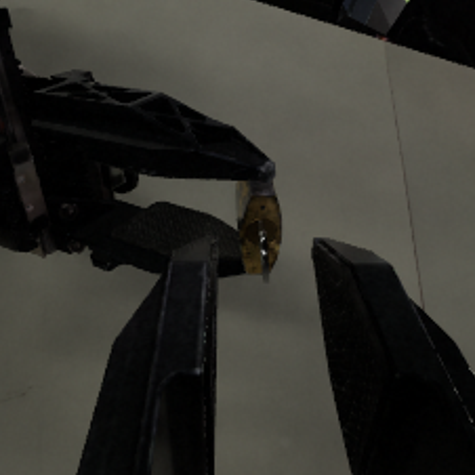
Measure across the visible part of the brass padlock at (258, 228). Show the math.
Actual span ≈ 2.6 cm
Endpoints: (258, 181), (258, 274)
Apparent span = 274 − 181 = 93 px
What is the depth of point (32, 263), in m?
0.28
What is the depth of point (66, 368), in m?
0.25
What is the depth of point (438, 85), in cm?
52.3
